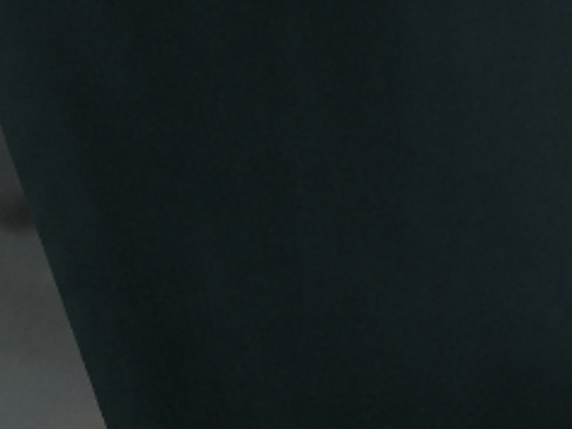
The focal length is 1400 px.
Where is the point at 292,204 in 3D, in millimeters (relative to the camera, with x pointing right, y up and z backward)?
(0, 0, -59)

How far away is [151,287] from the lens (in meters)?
0.06

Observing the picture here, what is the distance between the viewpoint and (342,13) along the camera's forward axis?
0.170 ft

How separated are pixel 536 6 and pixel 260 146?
12mm

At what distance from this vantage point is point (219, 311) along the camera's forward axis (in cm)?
6.3

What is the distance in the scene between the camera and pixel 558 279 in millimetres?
61

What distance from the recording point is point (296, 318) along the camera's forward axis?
0.208ft

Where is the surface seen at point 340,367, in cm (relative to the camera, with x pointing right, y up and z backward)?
(0.2, -0.7, -6.6)

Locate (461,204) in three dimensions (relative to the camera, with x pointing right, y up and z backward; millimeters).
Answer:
(7, 0, -58)

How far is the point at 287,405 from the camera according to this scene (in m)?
0.07

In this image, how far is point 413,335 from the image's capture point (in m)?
0.06

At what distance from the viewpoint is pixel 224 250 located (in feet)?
0.20

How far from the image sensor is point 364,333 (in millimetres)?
64
